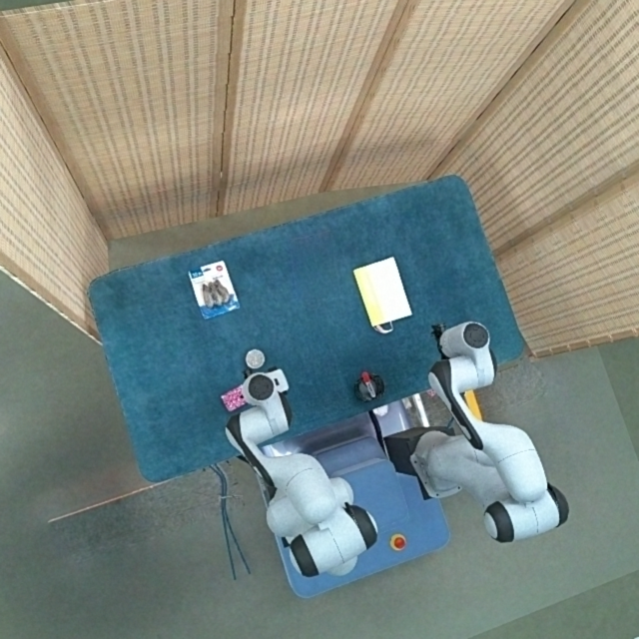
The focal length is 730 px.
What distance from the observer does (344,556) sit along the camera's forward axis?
1709 millimetres

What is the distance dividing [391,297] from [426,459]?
1.885 ft

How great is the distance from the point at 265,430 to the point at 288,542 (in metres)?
0.607

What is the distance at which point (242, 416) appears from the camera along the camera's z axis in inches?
76.77

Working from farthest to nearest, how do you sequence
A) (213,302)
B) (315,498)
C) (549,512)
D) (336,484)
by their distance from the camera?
(213,302) > (336,484) > (549,512) > (315,498)

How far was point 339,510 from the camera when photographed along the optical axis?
1.735 meters

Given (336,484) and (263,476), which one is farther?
(336,484)

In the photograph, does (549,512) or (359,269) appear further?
(359,269)

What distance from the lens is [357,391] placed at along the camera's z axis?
2.442m

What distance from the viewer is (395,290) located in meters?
2.560

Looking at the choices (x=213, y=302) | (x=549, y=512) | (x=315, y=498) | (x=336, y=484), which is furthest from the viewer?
(x=213, y=302)

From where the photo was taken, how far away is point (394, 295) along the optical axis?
256.0cm

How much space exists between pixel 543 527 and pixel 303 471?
62.6 centimetres

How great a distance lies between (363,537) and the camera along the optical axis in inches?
67.44

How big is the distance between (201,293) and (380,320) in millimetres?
628

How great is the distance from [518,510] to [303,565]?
55.9 cm

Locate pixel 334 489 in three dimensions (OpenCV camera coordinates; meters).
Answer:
(0.044, 0.480, 2.046)

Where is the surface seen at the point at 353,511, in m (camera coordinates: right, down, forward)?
(0.082, 0.460, 1.735)

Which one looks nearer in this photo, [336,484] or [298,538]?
[298,538]

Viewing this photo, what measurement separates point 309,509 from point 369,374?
0.782m

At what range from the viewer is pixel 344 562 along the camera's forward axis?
173.0cm

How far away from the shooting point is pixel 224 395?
2417 millimetres

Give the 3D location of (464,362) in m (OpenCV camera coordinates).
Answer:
(0.386, 0.115, 1.929)
